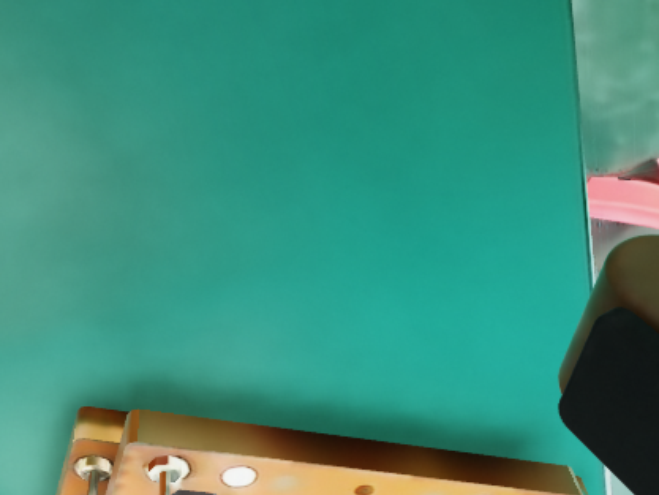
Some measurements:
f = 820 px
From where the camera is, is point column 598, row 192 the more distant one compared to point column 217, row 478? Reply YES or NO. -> YES
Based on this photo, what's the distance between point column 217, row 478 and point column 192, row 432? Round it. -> 2 cm
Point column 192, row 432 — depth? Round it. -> 24 cm
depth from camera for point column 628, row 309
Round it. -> 10 cm
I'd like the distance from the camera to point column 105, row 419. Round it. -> 26 cm
